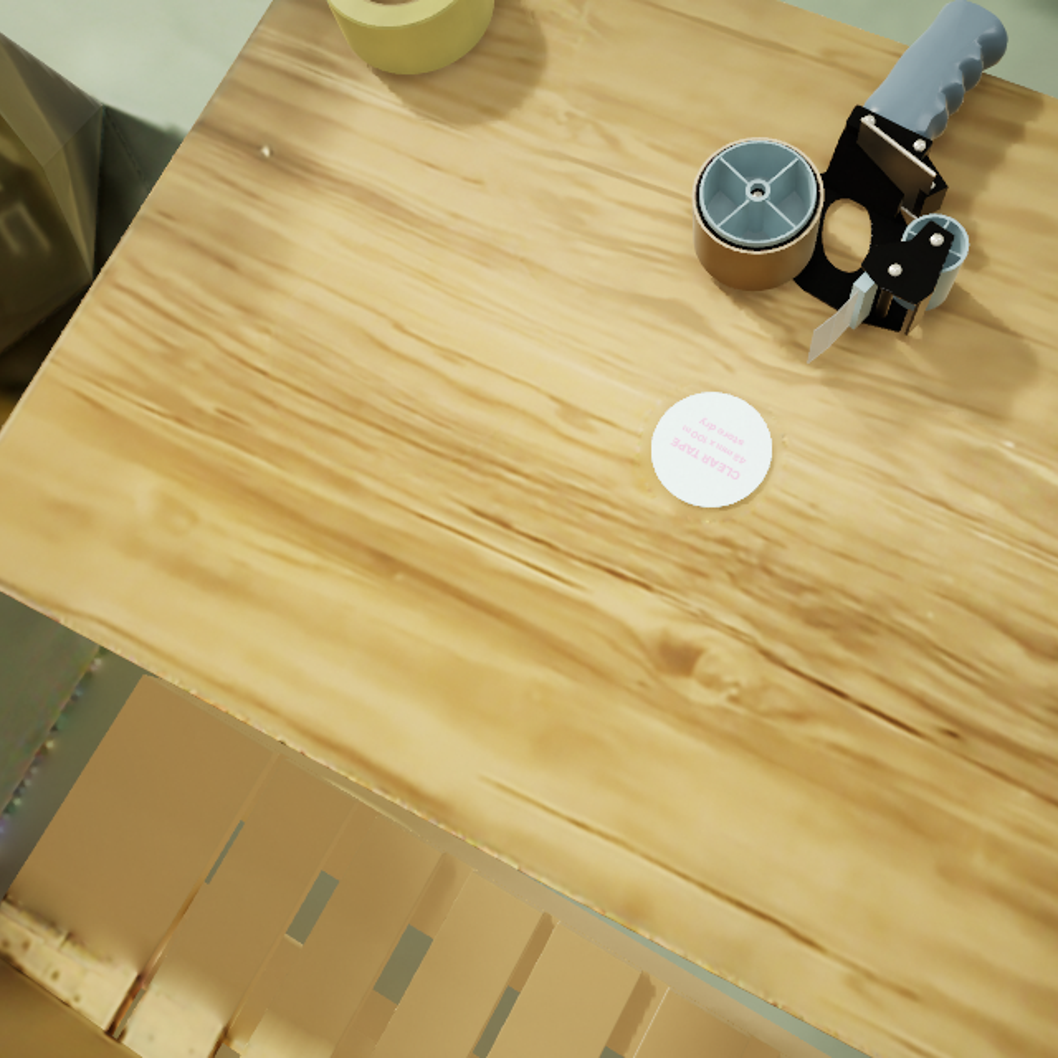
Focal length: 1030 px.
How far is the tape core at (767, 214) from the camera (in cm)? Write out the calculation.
Real span ≈ 7.8 cm
Edge pixels: (693, 214), (821, 214)
Apparent span = 821 - 693 = 128 px
Distance from the camera = focal length * real span / apparent span = 1030 * 7.8 / 128 = 62.8 cm
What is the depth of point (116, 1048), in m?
1.145
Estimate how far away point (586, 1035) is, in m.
1.127
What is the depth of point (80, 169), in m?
1.482
